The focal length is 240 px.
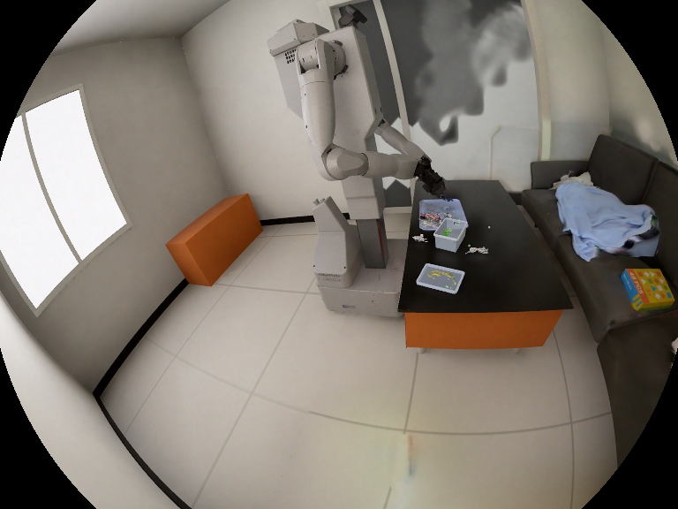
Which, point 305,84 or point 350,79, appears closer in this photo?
point 305,84

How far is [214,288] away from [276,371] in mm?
1185

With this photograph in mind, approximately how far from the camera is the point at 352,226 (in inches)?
54.91

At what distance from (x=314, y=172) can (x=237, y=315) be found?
1508 mm

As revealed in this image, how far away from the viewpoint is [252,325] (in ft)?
5.047

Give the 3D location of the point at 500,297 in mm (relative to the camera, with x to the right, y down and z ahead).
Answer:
(585, 156, 737)

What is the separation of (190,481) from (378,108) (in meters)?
1.995

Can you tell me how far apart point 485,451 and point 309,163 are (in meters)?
2.508

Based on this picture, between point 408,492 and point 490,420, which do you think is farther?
point 490,420

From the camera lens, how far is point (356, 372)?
1112 mm

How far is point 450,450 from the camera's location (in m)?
0.676

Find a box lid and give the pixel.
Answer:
[425,282]

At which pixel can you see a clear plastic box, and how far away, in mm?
[456,226], 1091 mm

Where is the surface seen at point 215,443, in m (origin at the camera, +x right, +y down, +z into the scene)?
(-0.627, 0.960, 0.856)

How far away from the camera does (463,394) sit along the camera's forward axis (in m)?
0.864

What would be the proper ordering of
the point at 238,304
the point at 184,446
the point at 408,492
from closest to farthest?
the point at 408,492 → the point at 184,446 → the point at 238,304

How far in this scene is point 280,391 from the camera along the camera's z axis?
1091 millimetres

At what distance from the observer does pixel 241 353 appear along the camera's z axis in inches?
53.23

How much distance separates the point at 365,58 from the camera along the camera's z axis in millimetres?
761
